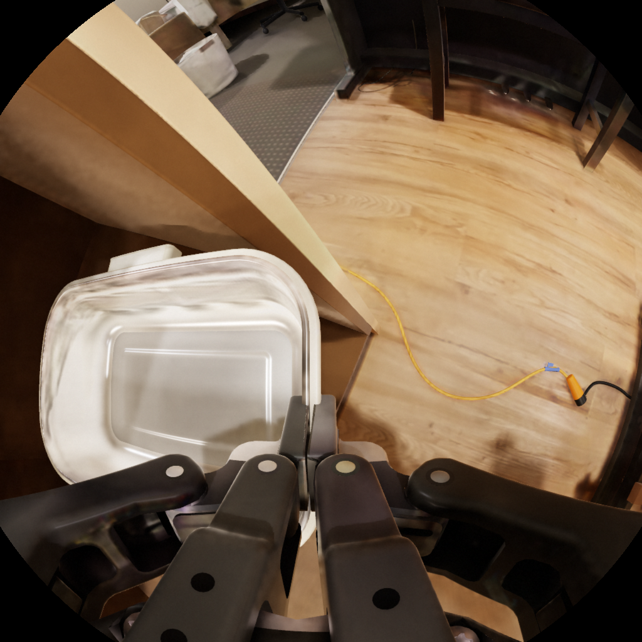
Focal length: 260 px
Is it more than 0.2m from the camera to the spot at pixel x=441, y=74? Return a boolean. -> true
The dark brown wooden furniture near x=441, y=59 or the spot at pixel x=362, y=449, farther from camera? -> the dark brown wooden furniture near x=441, y=59
what's the real distance the spot at pixel x=362, y=449 to the dark brown wooden furniture near x=441, y=59
Roughly is fine. -> 0.83m
